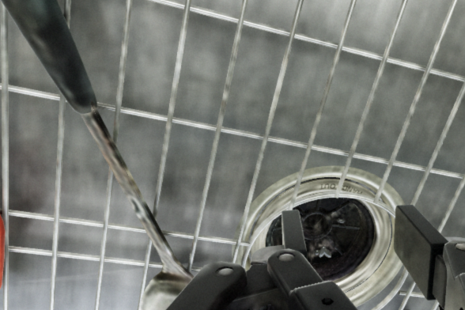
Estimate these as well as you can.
If we only count the gripper's forward direction, how far is the spot at (52, 71) from the fingertips? Use a full sentence.
Answer:
The gripper's remaining advance to be level with the spot at (52, 71) is 0.037 m.
What lateral correction lines the TCP up with the spot at (52, 71)? Use a full sentence.
Answer:
In the left-right direction, the spot at (52, 71) is displaced from the claw by 0.131 m to the left.
